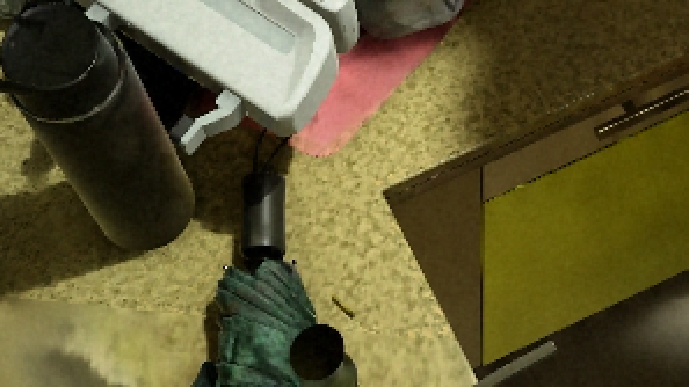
the black tumbler bottle at [98, 156] depth: 871 mm
the point at [312, 40] depth: 901 mm
the point at [165, 89] depth: 1042 mm
the point at [411, 283] depth: 1000 mm
the point at [75, 170] depth: 892 mm
